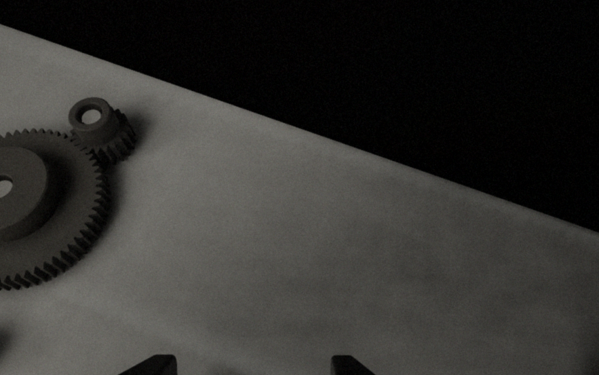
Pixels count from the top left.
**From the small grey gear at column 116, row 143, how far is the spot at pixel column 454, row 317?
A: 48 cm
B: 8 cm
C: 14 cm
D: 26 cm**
C: 14 cm

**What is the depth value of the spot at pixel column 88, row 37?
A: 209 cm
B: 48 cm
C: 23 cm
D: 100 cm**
C: 23 cm

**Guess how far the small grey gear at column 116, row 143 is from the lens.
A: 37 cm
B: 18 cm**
B: 18 cm

